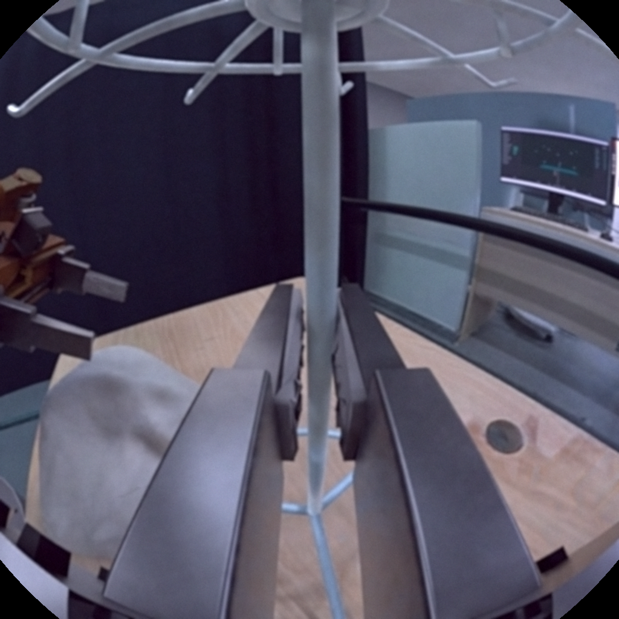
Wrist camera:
| farther from lens, the white wire hook stand at (x=320, y=22) or the surface at (x=319, y=535) | The surface at (x=319, y=535) |
| dist the surface at (x=448, y=495) to the white wire hook stand at (x=320, y=22) | 6.3cm |
| the surface at (x=448, y=495) camera depth | 1.6cm |
| the surface at (x=41, y=330) camera distance | 9.6cm |
| deeper object, the surface at (x=29, y=265) vs the surface at (x=276, y=0) | The surface at (x=29, y=265) |
| the surface at (x=347, y=480) depth (from camera) | 12.5cm |
